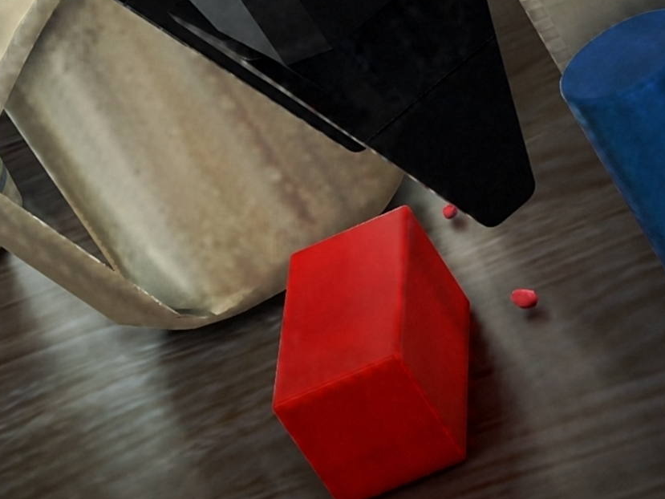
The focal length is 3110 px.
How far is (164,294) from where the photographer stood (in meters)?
0.731

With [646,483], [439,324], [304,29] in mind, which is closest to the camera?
[304,29]

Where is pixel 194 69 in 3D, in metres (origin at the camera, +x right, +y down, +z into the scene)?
(-0.031, -0.040, 0.696)

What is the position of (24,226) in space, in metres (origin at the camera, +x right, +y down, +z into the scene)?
(-0.069, -0.005, 0.700)

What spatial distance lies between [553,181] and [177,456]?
4.17 inches

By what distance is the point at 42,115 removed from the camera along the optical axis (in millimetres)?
708

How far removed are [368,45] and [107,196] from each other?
0.230 meters

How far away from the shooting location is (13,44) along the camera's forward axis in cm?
68.2

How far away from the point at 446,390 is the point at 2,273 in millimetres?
216

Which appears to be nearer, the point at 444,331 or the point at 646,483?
the point at 646,483

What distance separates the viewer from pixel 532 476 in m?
0.618

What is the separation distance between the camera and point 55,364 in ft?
2.509

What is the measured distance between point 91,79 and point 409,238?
3.38 inches

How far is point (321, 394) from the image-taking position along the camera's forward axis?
2.055ft

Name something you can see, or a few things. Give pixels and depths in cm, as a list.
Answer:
- red block (398, 307): 63.6 cm

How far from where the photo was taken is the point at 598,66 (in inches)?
23.85

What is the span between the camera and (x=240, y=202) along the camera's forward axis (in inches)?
27.99

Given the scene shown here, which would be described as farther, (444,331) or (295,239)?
(295,239)
